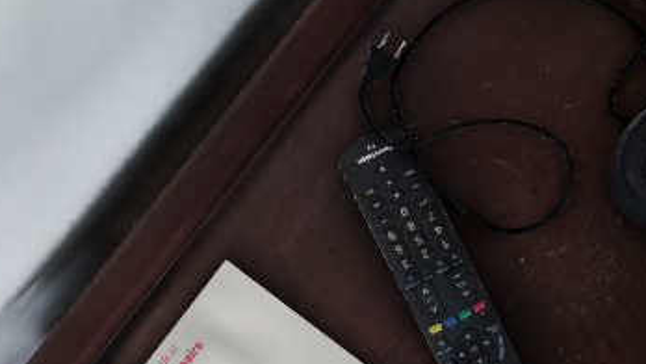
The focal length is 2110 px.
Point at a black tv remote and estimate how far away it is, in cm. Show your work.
Location: (401, 192)
Edge pixels: (402, 294), (471, 260)
Size in pixels = √((471 − 402)² + (294 − 260)²) = 77 px
True size ≈ 5.1 cm
Depth = focal length × true size / size in pixels = 2110 × 5.1 / 77 = 139.8 cm
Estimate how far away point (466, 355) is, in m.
1.388
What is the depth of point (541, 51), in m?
1.449
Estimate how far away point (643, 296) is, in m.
1.412
